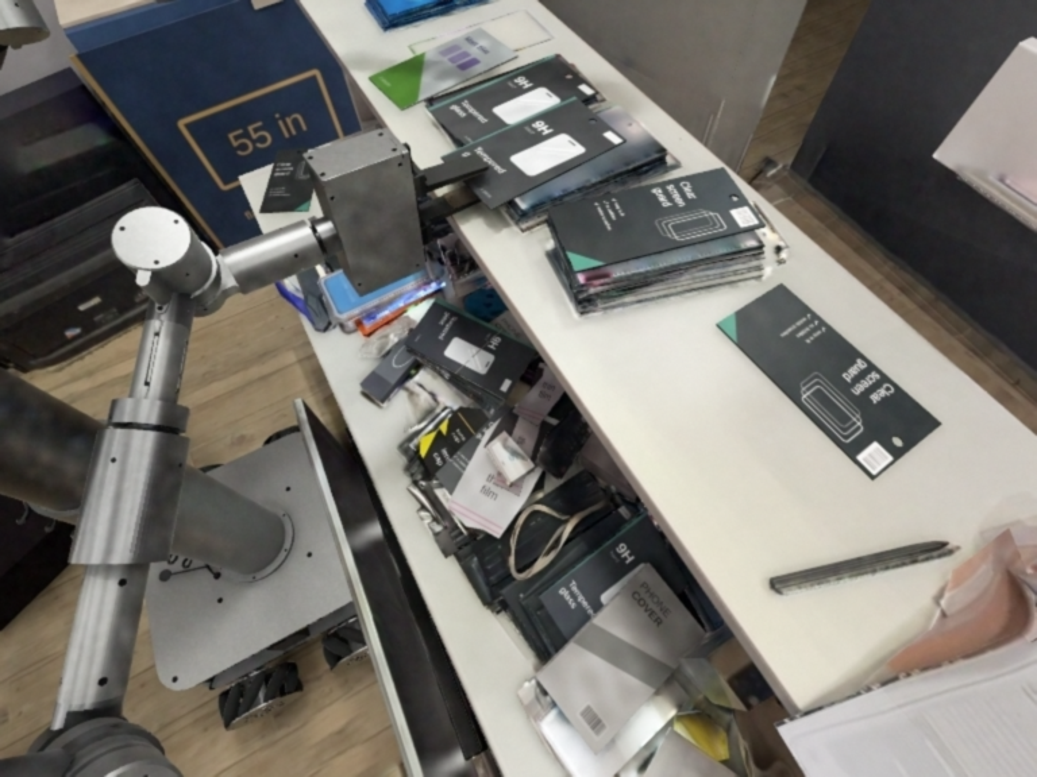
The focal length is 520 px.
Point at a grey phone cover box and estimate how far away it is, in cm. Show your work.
Pixel: (609, 677)
Endpoints: (565, 714), (680, 600)
Apparent size = √((680 − 565)² + (714 − 600)²) = 162 px
Physical size ≈ 18.4 cm
Distance from the camera = focal length × physical size ÷ apparent size = 520 × 18.4 ÷ 162 = 59.1 cm
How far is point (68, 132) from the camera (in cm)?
154.2
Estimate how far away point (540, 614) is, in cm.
63.5
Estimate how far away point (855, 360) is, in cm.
46.5
